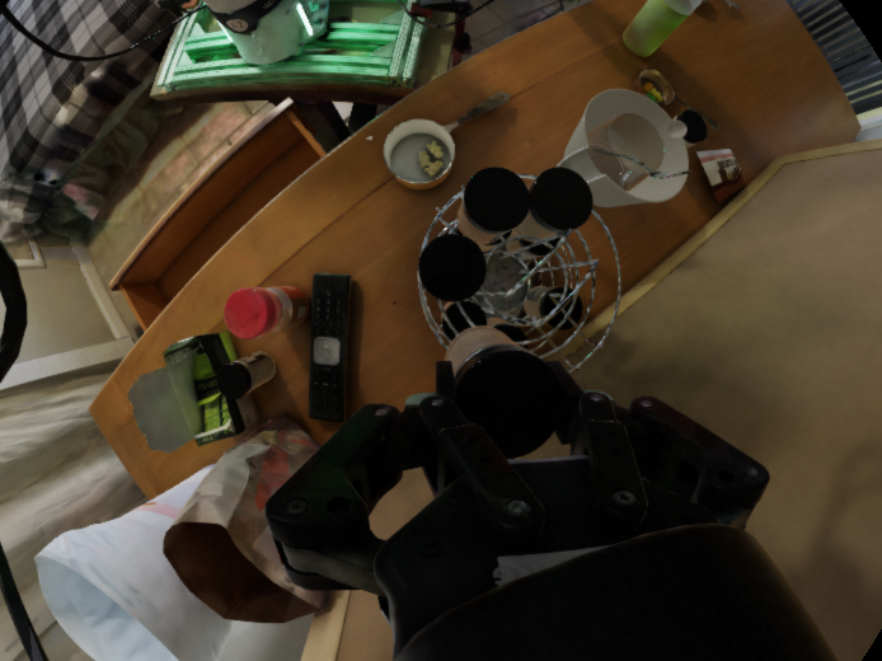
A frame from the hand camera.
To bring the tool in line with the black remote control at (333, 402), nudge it left.
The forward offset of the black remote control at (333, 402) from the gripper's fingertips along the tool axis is 266 mm.
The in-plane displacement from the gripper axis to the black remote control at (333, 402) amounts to 150 mm left and 159 mm down.
